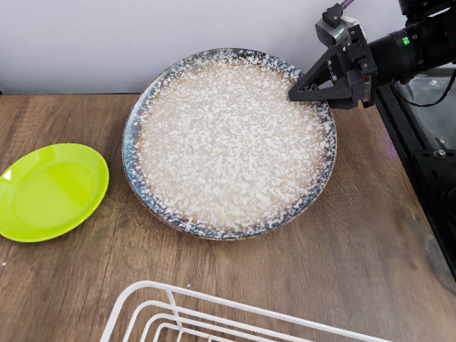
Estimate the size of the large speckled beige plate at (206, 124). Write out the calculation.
Real size ≈ 27.2 cm
Edges: (122, 144), (336, 144)
Size in the image = 336 - 122 = 214 px
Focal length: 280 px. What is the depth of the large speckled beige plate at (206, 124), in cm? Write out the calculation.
Depth = focal length * real size / size in the image = 280 * 27.2 / 214 = 35.6 cm
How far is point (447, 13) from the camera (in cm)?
27.9
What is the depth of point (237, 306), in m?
0.211
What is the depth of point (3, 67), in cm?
53.5
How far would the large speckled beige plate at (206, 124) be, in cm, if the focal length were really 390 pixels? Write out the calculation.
Depth = focal length * real size / size in the image = 390 * 27.2 / 214 = 49.6 cm
